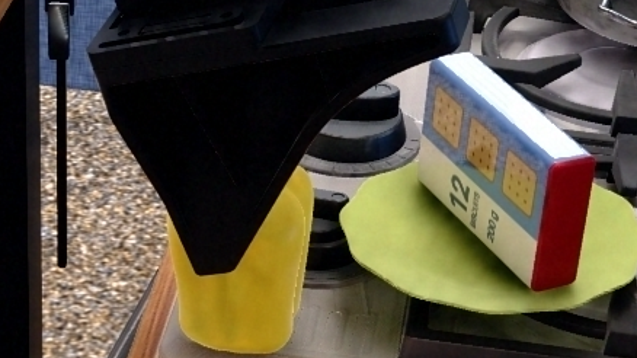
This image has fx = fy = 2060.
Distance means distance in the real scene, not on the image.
Measure the straight-line distance from the spot at pixel <26, 12> to the spot at pixel <85, 226>. 62.5 cm
How far is the spot at pixel <608, 80> from where the picture was taken? 81.3 cm
Given the spot at pixel <26, 12> and the spot at pixel <85, 226>, return the one closer to the camera. The spot at pixel <26, 12>
